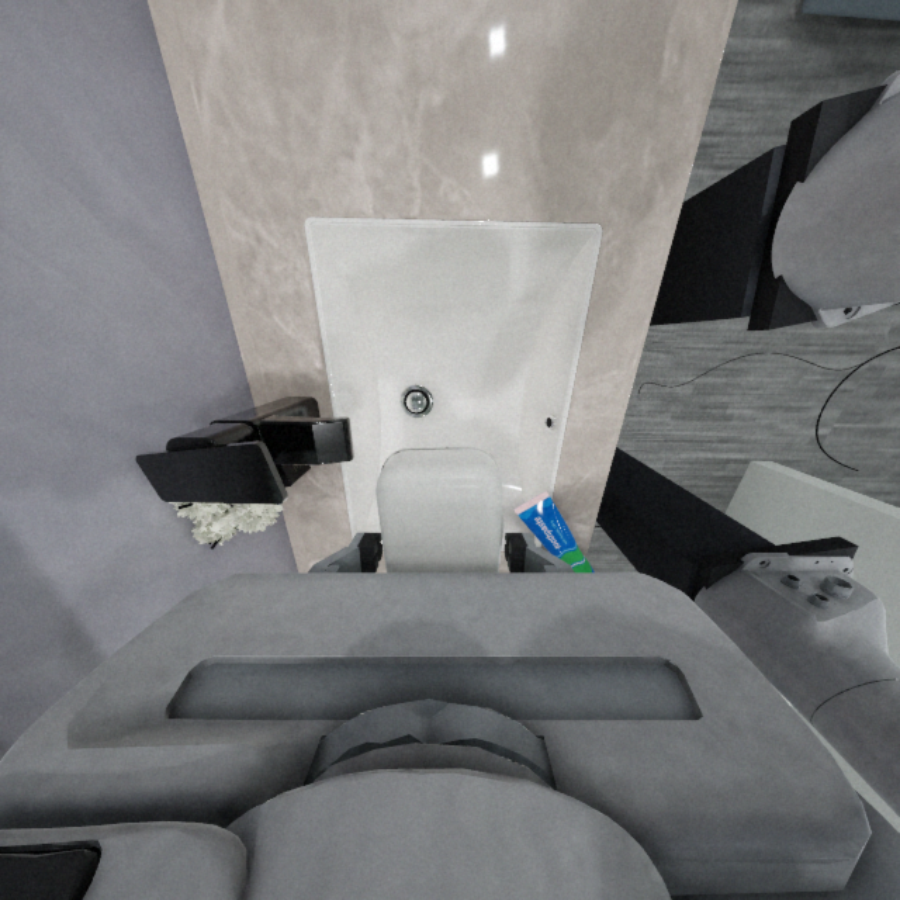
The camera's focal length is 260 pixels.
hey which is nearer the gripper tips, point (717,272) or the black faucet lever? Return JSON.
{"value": "black faucet lever"}
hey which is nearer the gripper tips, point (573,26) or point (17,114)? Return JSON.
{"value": "point (17,114)"}
